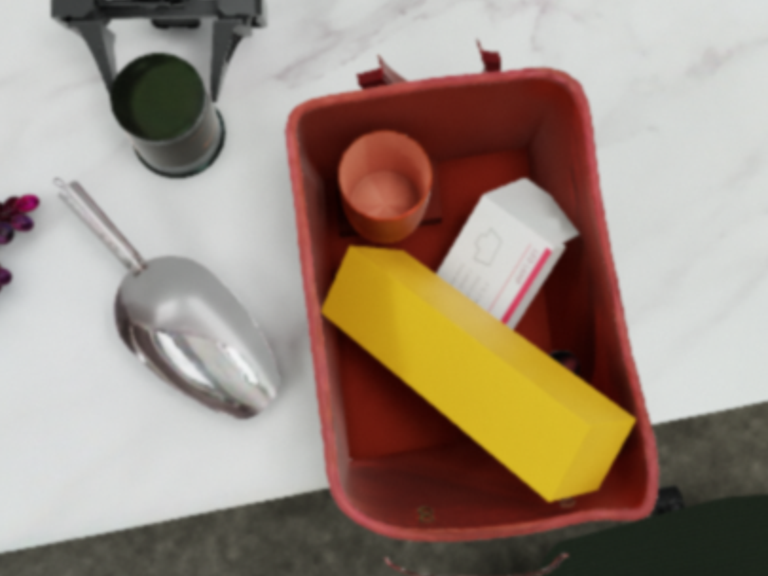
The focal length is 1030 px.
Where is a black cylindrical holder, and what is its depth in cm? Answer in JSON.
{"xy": [186, 141], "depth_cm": 93.0}
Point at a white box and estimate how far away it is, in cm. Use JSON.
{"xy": [512, 243], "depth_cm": 90.1}
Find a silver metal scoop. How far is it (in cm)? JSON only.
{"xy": [203, 347], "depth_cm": 96.2}
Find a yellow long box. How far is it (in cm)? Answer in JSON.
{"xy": [571, 431], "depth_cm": 75.1}
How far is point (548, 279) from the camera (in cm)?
98.1
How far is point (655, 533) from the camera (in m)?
1.23
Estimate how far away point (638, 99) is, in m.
1.04
